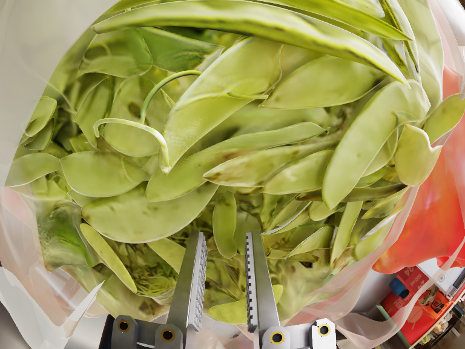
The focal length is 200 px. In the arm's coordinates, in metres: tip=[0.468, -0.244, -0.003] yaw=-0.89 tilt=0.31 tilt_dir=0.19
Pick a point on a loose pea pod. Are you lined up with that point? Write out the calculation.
Loose pea pod: at (221, 211)
Going straight down, the gripper lands at: (224, 241)
Offset right in the picture ≈ -0.002 m
Offset up in the picture ≈ 0.025 m
Picture right, in the arm's axes = (cos(yaw), sin(yaw)) = (cos(-0.89), sin(-0.89)) = (0.629, -0.777)
Picture up, in the arm's axes = (-sin(yaw), cos(yaw)) = (0.777, 0.629)
Move = offset right * picture right + offset up * picture up = -0.002 * (0.629, -0.777) + 0.025 * (0.777, 0.629) = (0.018, 0.017) m
Target = tip + move = (0.468, -0.244) + (0.018, 0.017) = (0.486, -0.227) m
Distance to move = sqrt(0.018^2 + 0.017^2) = 0.025 m
Lined up (within 0.02 m)? 0.025 >= 0.02, so no
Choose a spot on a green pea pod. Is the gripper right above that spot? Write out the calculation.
Green pea pod: at (86, 232)
Going straight down, the gripper lands at: (224, 241)
Offset right in the picture ≈ -0.130 m
Offset up in the picture ≈ -0.024 m, after correcting for the viewing angle (in raw pixels, the point is above the landing spot)
Picture right, in the arm's axes = (cos(yaw), sin(yaw)) = (cos(-0.89), sin(-0.89)) = (0.629, -0.777)
Picture up, in the arm's axes = (-sin(yaw), cos(yaw)) = (0.777, 0.629)
Move = offset right * picture right + offset up * picture up = -0.130 * (0.629, -0.777) + (-0.024) * (0.777, 0.629) = (-0.100, 0.086) m
Target = tip + move = (0.468, -0.244) + (-0.100, 0.086) = (0.368, -0.158) m
Distance to move = sqrt((-0.100)^2 + 0.086^2) = 0.132 m
Lined up (within 0.02 m)? 0.132 >= 0.02, so no
